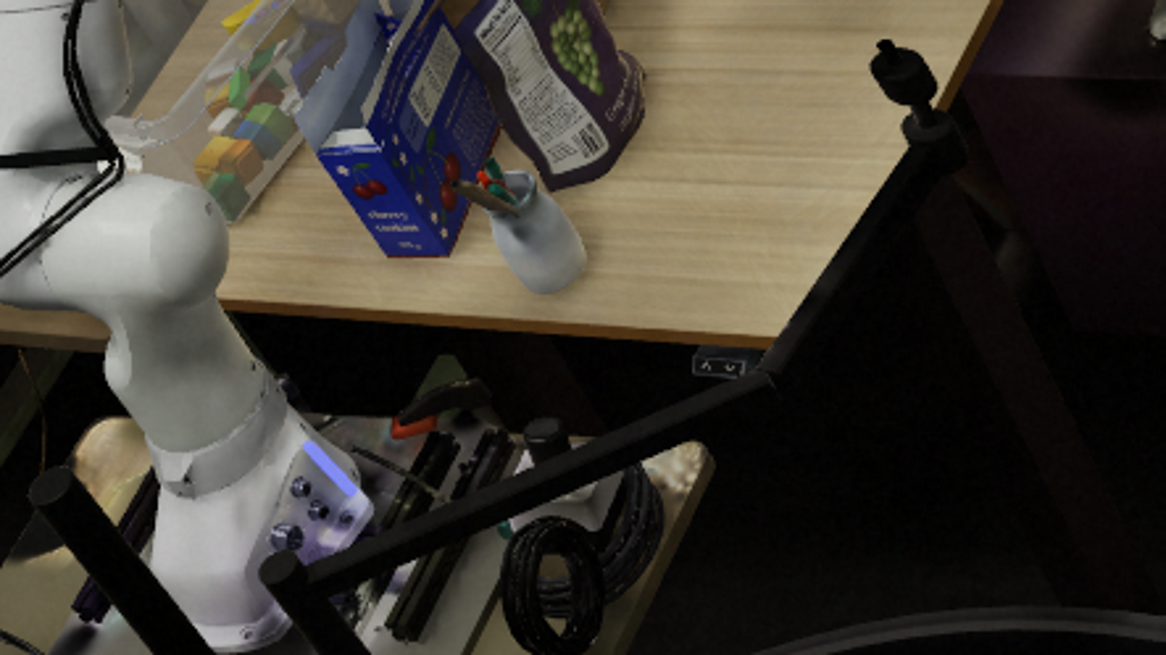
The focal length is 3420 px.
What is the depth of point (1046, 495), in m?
3.35
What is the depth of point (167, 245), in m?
2.62
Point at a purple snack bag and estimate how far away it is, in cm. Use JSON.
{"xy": [554, 74], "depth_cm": 296.1}
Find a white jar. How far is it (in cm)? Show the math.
Location: (551, 259)
Edge pixels: (500, 253), (562, 212)
Size in the image = sqrt((562 - 500)^2 + (253 - 212)^2) = 74 px
True size ≈ 6.4 cm
Distance = focal length * true size / size in the image = 3420 * 6.4 / 74 = 295.8 cm
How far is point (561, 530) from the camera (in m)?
2.66
